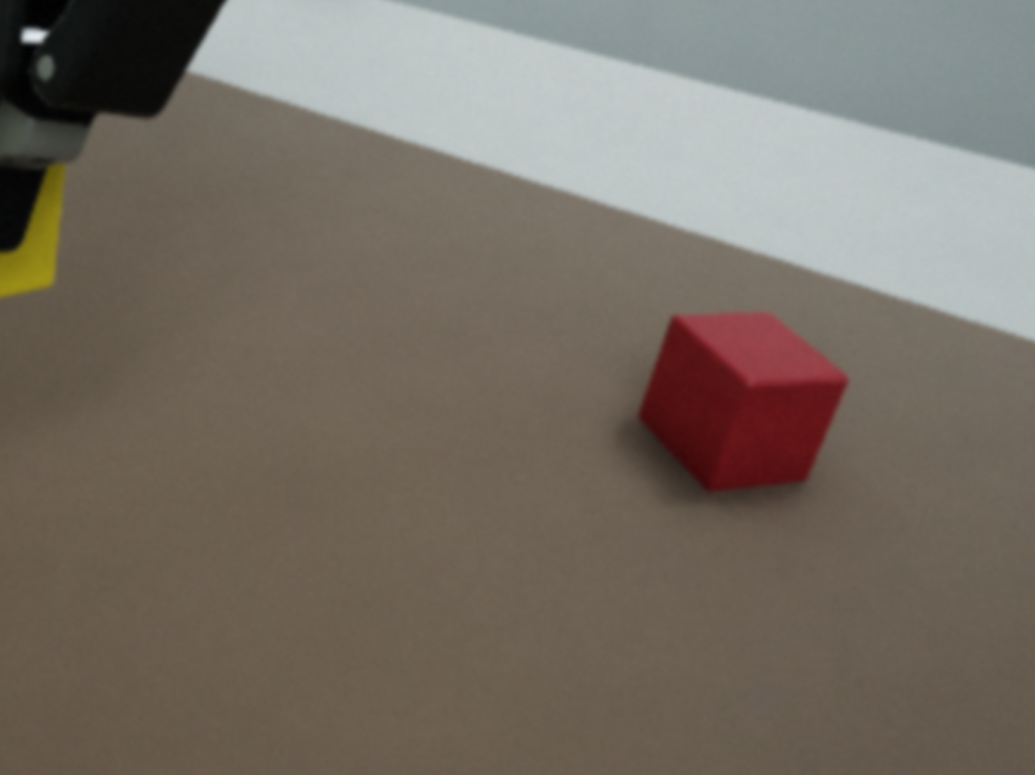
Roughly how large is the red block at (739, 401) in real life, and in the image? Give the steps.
Real size ≈ 6.8 cm
Endpoints: (655, 366), (824, 437)
Size in pixels = sqrt((824 - 655)^2 + (437 - 366)^2) = 183 px
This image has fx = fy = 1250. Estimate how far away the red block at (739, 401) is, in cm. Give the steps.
Distance = focal length * real size / size in pixels = 1250 * 6.8 / 183 = 46.4 cm
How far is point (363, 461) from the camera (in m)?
0.447
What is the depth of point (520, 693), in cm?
36.0
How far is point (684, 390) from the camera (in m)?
0.480
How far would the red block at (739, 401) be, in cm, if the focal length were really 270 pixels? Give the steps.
Distance = focal length * real size / size in pixels = 270 * 6.8 / 183 = 10.0 cm
